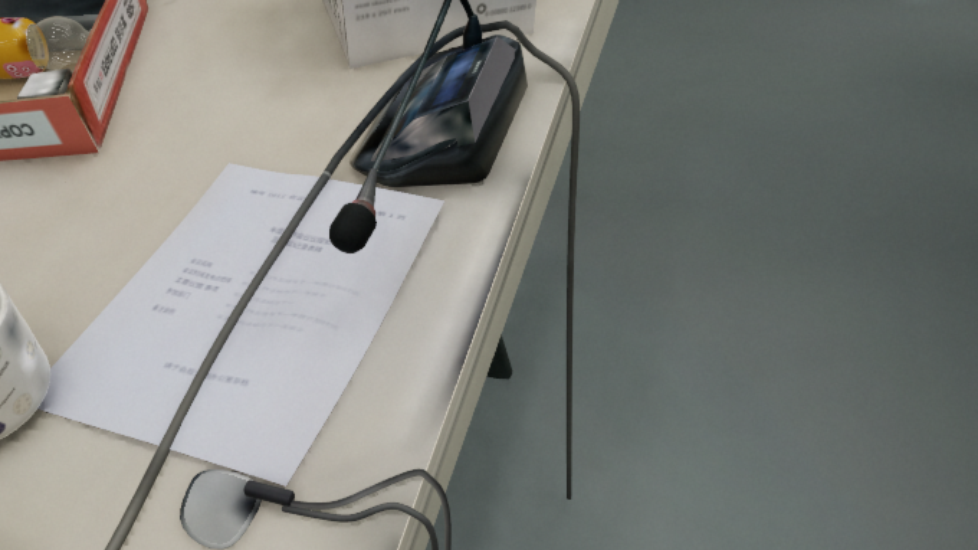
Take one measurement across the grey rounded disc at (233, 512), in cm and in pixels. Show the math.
Actual size ≈ 5.1 cm
Opposite edges: (222, 549), (246, 476)
Apparent size = √((246 - 222)² + (549 - 476)²) = 77 px
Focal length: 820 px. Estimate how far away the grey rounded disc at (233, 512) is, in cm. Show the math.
Distance from the camera = focal length · actual size / apparent size = 820 · 5.1 / 77 = 54.3 cm
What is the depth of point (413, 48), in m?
0.91
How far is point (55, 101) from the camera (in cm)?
75.8
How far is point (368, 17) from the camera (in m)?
0.87
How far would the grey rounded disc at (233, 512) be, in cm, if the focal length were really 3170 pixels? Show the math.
Distance from the camera = focal length · actual size / apparent size = 3170 · 5.1 / 77 = 210.0 cm
